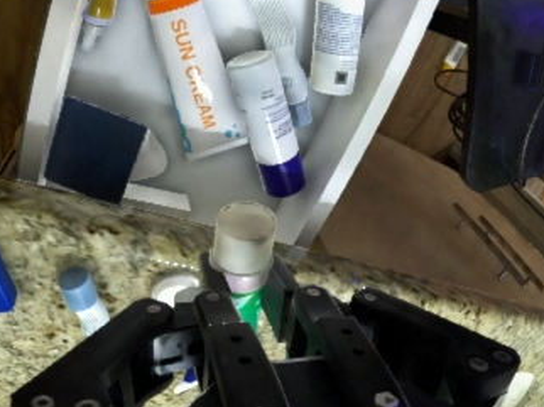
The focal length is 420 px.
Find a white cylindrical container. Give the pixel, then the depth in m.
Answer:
[331,80], 0.308 m

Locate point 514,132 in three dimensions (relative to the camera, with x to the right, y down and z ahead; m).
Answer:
(0.280, -0.082, 0.421)

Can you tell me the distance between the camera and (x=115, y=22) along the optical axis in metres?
0.272

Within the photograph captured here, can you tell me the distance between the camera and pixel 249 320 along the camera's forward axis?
0.176 meters

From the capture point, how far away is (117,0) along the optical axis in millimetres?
264

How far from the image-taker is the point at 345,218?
0.483 metres

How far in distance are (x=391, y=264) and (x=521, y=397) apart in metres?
0.545

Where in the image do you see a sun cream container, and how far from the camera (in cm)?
[200,130], 31.8 cm

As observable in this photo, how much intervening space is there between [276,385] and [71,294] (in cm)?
17.7

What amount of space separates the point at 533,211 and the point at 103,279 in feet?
3.720

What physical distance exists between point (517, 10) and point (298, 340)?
39.8 centimetres

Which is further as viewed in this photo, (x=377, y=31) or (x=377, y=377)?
(x=377, y=31)

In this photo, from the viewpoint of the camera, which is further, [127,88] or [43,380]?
[127,88]

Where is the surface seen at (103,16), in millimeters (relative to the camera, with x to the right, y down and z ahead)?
(-108, -131, 248)

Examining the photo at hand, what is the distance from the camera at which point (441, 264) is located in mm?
513

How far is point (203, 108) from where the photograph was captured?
0.304m

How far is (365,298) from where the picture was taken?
0.131 metres

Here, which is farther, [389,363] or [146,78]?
[146,78]

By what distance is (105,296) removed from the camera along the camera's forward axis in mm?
248
